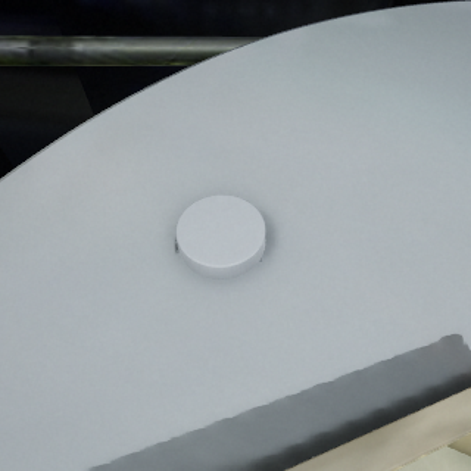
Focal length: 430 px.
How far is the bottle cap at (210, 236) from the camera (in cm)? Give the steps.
True size ≈ 4.0 cm
Opposite edges: (175, 236), (266, 236)
Size in pixels = 266 - 175 = 91 px
Distance from the camera = focal length * true size / size in pixels = 430 * 4.0 / 91 = 18.9 cm
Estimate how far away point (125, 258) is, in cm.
19.3
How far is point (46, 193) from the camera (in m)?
0.21
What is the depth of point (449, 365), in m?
0.17
